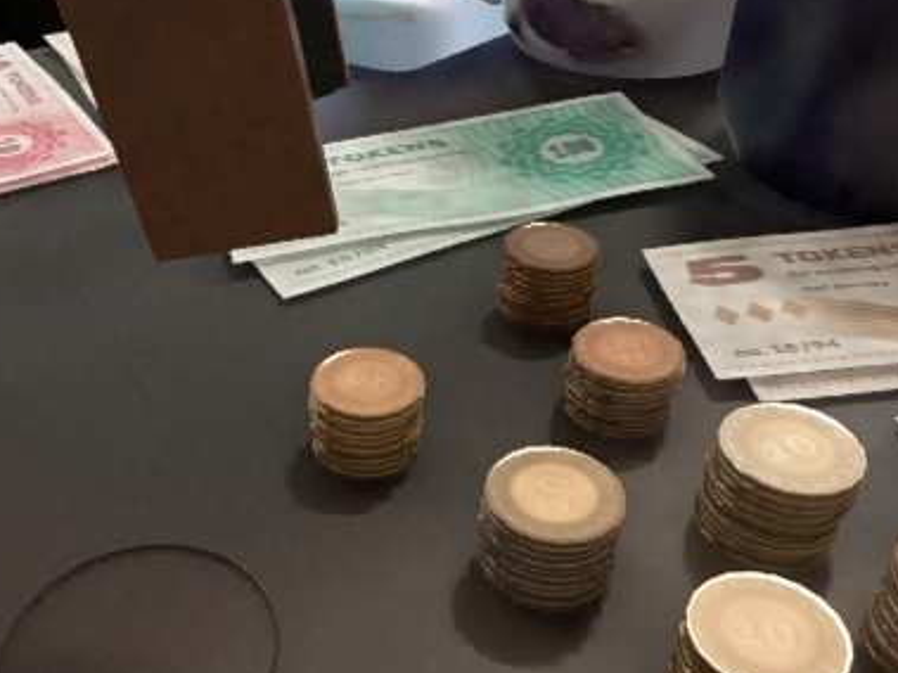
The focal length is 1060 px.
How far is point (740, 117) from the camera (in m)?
0.349
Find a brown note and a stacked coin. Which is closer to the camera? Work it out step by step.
Brown note: at (825, 295), depth ≈ 29.8 cm
Stacked coin: at (550, 498), depth ≈ 21.3 cm
Compare the depths: 21.3 < 29.8
Answer: stacked coin
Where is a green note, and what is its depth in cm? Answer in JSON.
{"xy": [382, 188], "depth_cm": 36.0}
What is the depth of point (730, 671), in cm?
17.9
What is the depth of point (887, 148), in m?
0.313
